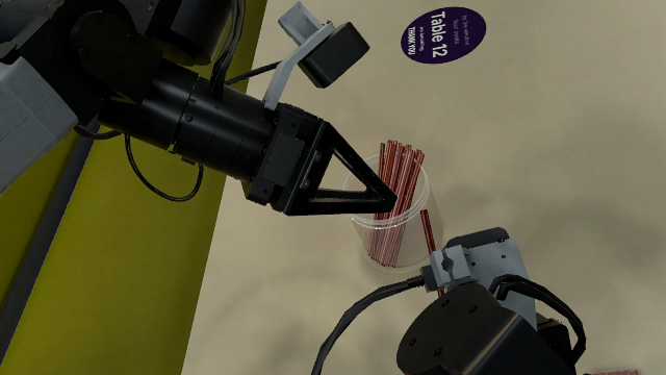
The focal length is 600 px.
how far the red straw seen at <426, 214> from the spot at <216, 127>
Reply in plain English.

Going straight from the red straw seen at <426, 214> to the spot at <216, 127> covers 17.7 centimetres.

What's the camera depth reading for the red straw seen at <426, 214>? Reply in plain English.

Seen from the camera, the red straw seen at <426, 214> lies at a depth of 46.8 centimetres.

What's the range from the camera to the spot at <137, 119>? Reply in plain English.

The spot at <137, 119> appears at a camera distance of 38.2 centimetres.

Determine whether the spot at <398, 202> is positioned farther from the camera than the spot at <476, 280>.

yep

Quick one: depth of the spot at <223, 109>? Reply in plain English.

The distance between the lens and the spot at <223, 109> is 39.1 centimetres.

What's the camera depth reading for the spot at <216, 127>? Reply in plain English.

In camera coordinates, the spot at <216, 127> has a depth of 38.9 centimetres.

